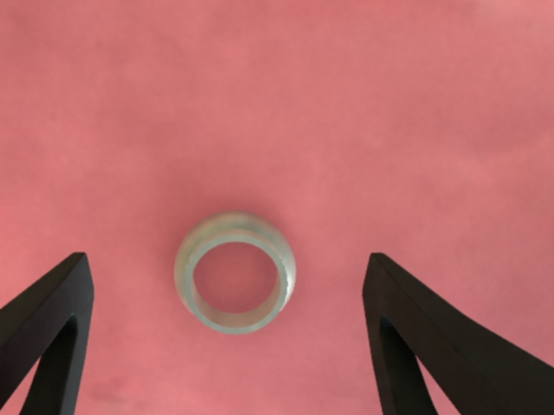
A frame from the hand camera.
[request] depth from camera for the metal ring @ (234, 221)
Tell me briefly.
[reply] Its depth is about 15.3 centimetres.
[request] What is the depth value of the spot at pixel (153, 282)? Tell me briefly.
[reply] 16.3 centimetres.
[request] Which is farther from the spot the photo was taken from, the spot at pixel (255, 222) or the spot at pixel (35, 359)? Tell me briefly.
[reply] Looks like the spot at pixel (255, 222).
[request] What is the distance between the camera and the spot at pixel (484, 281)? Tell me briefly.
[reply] I'd estimate 17.5 centimetres.
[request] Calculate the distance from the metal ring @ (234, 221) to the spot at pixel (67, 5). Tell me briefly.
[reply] Best guess: 8.2 centimetres.
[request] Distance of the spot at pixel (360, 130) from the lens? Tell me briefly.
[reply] It's about 16.2 centimetres away.
